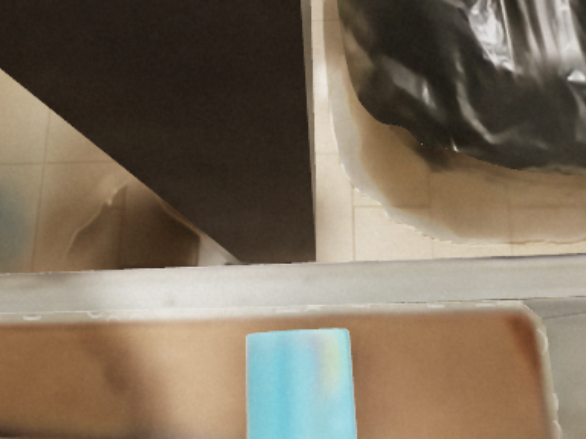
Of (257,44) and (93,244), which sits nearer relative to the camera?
(257,44)

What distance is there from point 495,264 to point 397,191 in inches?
30.99

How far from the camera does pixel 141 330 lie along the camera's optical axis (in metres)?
0.11

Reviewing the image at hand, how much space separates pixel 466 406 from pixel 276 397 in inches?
1.76

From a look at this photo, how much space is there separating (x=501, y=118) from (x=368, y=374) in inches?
18.97

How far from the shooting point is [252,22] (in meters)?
0.18

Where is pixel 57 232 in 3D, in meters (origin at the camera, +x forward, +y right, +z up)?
(0.897, -0.444, -0.024)

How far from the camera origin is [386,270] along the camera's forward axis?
0.11m

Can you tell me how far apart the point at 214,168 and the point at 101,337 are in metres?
0.25

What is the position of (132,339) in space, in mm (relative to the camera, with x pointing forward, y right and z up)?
(106, -36, -27)

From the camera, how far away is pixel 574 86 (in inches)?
18.90

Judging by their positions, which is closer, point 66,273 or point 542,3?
point 66,273

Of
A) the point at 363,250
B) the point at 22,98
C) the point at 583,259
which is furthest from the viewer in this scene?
the point at 22,98

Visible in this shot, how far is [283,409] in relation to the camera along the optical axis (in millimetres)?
81

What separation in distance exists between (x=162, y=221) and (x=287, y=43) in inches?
29.16

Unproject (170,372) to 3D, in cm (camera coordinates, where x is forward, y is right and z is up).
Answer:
(10.4, -2.7, -3.4)

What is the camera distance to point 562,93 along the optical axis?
0.48 meters

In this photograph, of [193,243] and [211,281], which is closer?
[211,281]

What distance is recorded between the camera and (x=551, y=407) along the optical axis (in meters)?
0.10

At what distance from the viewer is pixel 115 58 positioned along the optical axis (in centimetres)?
20.9

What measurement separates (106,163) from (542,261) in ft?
3.04

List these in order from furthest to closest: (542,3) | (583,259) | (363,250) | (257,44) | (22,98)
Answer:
(22,98), (363,250), (542,3), (257,44), (583,259)

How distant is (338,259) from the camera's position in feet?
2.80
